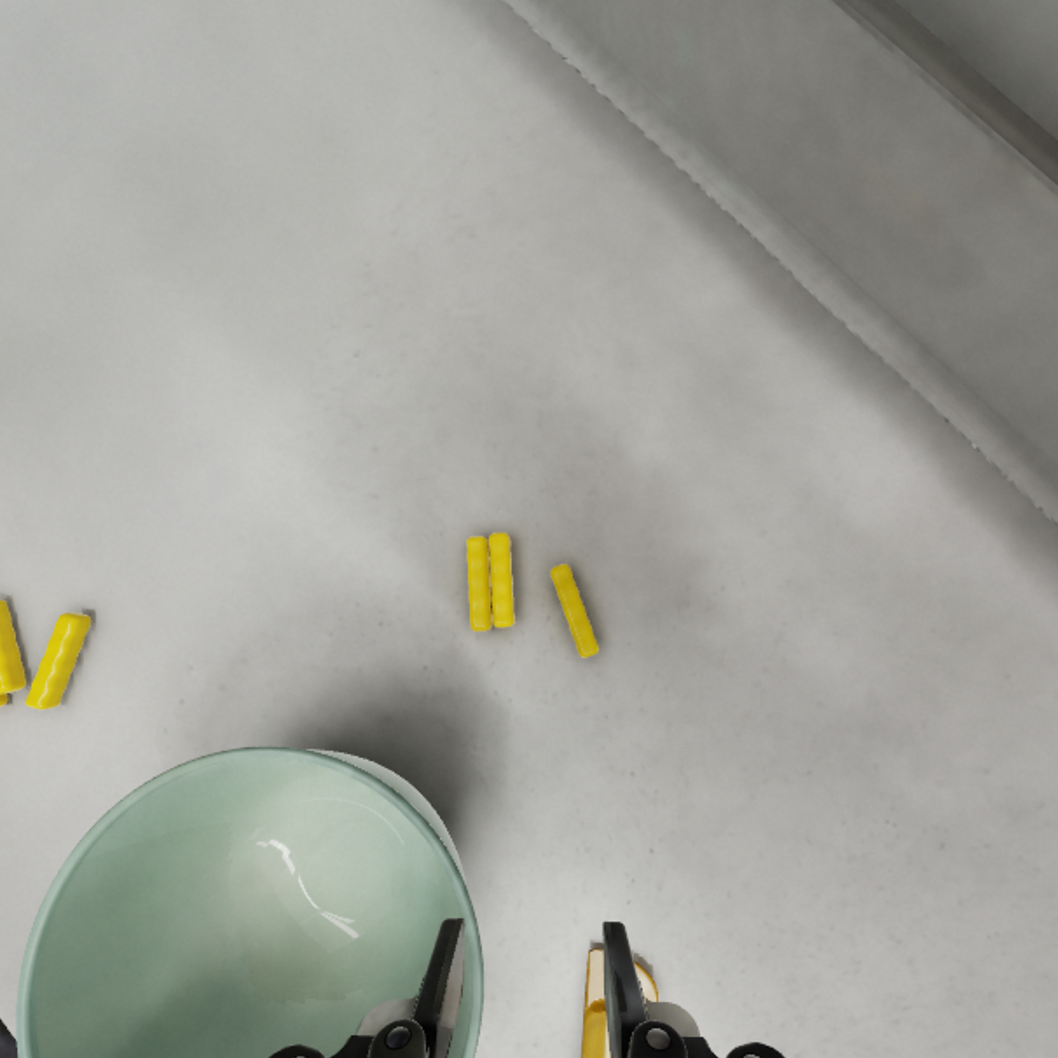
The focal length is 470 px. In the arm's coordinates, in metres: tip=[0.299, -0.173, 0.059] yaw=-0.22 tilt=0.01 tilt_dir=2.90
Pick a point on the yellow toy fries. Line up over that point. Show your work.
Yellow toy fries: pixel (9, 666)
Going straight down, the gripper lands at: (543, 801)
Gap right in the image: about -0.294 m
Gap up in the image: about 0.073 m
Image right, in the arm's axes = (cos(yaw), sin(yaw)) = (cos(-0.22), sin(-0.22)) = (0.976, -0.218)
Image up, in the arm's axes = (-sin(yaw), cos(yaw)) = (0.218, 0.976)
Move = gap right * image right + gap up * image up = -0.294 * (0.976, -0.218) + 0.073 * (0.218, 0.976) = (-0.271, 0.135) m
New position = tip + move = (0.299, -0.173) + (-0.271, 0.135) = (0.028, -0.038) m
Distance to move = sqrt((-0.271)^2 + 0.135^2) = 0.303 m
Lined up already (within 0.02 m)? 0.303 >= 0.02, so no
